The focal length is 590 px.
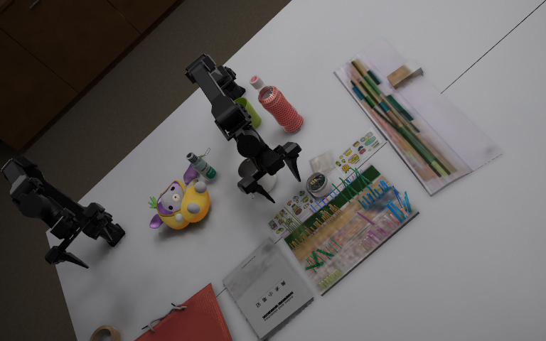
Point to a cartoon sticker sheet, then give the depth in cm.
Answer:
(346, 160), 160.2 cm

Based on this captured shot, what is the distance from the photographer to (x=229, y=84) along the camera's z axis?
1.958 meters

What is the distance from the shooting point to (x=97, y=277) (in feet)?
6.211

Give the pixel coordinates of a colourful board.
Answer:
[320, 244]

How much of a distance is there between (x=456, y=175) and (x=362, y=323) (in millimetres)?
408

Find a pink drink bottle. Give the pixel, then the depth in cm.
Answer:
(275, 97), 166.8 cm

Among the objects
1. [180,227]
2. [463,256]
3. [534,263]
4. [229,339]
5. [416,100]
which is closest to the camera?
[534,263]

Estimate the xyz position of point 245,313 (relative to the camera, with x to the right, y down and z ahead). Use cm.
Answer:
(-6.9, 36.2, 149.1)

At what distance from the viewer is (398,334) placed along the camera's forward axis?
126.7 centimetres

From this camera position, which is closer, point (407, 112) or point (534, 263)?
point (534, 263)

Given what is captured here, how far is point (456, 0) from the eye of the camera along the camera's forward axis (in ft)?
5.601

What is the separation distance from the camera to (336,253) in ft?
4.754

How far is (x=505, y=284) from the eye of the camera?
120.5cm

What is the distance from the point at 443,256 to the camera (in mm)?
1309

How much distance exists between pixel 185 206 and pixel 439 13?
3.068 ft

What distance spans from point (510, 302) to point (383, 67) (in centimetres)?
79.3

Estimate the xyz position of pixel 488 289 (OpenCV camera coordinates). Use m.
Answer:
(0.446, 0.246, 1.217)

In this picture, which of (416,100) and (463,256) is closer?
(463,256)

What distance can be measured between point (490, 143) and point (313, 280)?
535 mm

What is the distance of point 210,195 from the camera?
1.820 m

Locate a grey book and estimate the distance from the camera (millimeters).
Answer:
(264,289), 1504 millimeters

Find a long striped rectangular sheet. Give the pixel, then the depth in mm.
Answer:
[434, 121], 1517 mm
